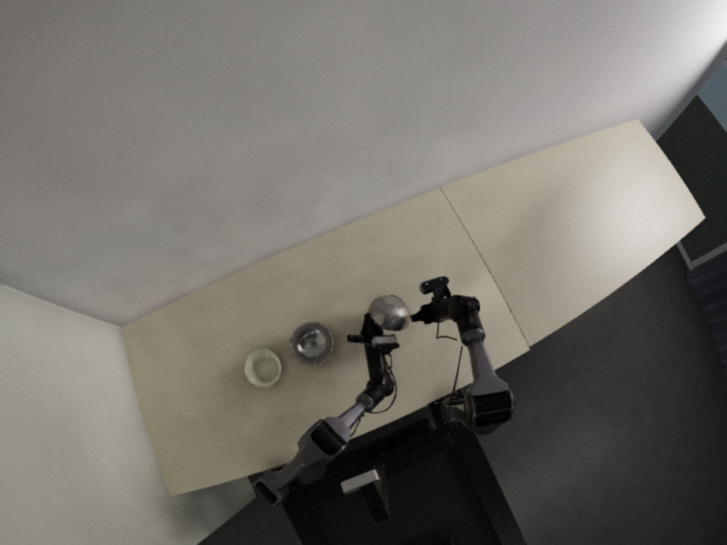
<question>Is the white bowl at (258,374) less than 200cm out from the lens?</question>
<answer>yes</answer>
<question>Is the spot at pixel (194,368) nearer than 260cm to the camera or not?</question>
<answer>yes</answer>
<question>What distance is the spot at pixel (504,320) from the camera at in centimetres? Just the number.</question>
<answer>114.3</answer>
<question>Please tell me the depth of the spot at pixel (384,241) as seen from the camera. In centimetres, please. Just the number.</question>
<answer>125.4</answer>
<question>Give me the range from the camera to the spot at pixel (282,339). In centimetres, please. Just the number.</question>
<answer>115.5</answer>
